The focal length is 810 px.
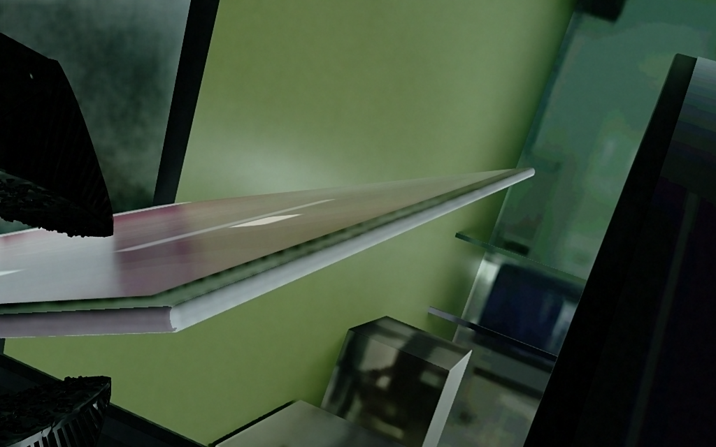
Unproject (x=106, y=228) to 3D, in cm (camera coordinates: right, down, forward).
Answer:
(-5.9, 0.1, 19.0)

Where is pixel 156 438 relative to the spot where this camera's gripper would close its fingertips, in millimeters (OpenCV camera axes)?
(-35, 87, 207)

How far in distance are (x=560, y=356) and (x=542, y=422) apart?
1.33 inches

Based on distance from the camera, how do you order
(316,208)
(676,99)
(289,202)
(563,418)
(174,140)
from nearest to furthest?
(563,418) < (316,208) < (289,202) < (676,99) < (174,140)

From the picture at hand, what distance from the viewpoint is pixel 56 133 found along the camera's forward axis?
16.0cm

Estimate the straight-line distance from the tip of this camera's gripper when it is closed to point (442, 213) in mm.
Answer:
124

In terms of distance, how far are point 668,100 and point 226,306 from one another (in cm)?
39.4

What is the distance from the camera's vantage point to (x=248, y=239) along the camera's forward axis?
219mm

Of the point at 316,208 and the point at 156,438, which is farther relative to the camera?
the point at 156,438

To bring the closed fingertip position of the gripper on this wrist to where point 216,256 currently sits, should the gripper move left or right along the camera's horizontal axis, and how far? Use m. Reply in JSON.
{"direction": "right", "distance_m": 0.034}

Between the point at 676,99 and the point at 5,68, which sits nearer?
the point at 5,68

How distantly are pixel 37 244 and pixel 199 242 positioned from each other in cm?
10.2

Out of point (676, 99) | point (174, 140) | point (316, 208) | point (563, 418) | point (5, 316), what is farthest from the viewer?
point (174, 140)

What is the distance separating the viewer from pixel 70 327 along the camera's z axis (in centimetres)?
13.5

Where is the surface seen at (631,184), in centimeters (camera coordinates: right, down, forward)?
(13.2, -1.9, 39.5)

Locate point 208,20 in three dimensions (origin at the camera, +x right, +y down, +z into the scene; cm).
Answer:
(-10.2, -13.8, 55.0)

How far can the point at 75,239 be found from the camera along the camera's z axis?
303 mm

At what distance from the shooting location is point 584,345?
0.303 meters

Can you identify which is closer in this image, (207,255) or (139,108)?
(207,255)

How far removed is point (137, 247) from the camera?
0.234 metres

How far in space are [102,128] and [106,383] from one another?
12.08 inches

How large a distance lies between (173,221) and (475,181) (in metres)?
0.137

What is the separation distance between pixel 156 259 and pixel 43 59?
0.188 ft

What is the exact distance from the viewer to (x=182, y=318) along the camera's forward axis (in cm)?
12.9

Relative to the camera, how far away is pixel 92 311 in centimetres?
13.4

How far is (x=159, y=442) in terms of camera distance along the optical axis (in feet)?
1.333

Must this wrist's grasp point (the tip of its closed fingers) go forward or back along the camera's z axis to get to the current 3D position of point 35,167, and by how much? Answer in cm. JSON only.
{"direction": "back", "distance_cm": 4.9}
